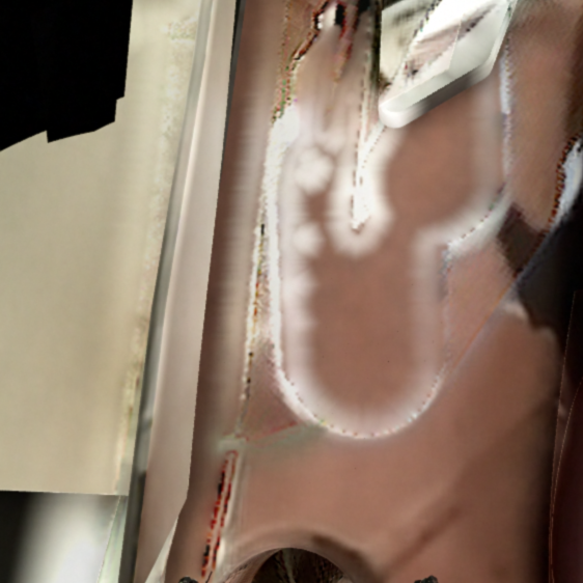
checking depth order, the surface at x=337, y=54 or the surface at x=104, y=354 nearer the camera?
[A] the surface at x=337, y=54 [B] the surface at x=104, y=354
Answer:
[B]
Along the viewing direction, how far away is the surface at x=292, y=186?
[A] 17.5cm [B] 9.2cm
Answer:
[A]
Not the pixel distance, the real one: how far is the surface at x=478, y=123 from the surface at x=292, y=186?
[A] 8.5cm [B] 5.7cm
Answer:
[B]
